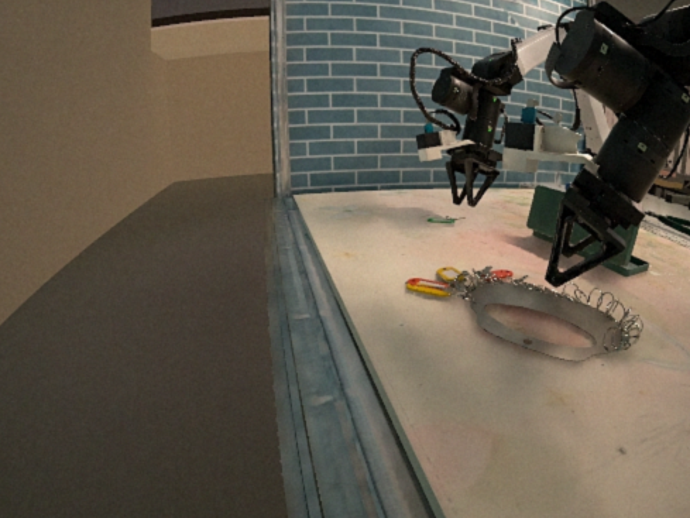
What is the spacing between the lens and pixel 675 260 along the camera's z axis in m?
0.483

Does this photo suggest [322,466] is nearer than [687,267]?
Yes

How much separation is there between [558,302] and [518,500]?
0.246 meters

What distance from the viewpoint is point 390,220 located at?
666 mm

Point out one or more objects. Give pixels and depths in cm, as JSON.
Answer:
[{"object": "grey keyring", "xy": [510, 291], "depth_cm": 37.8}]

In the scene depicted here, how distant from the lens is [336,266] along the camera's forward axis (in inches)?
18.31

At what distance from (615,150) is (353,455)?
0.306 metres

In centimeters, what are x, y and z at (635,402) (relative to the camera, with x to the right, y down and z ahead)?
(20.9, 10.0, 20.9)

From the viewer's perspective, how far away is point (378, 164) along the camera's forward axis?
3.284 ft

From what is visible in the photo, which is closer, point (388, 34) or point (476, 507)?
point (476, 507)

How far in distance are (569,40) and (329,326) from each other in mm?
325

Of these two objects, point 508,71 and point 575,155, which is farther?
point 508,71

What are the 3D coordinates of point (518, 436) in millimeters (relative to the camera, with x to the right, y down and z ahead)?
(104, 105, 199)

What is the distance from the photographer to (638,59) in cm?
20.3

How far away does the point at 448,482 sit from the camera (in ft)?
0.568

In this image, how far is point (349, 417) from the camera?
0.249 meters

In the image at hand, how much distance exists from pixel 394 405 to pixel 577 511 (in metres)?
0.131

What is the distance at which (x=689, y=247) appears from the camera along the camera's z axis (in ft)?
1.808
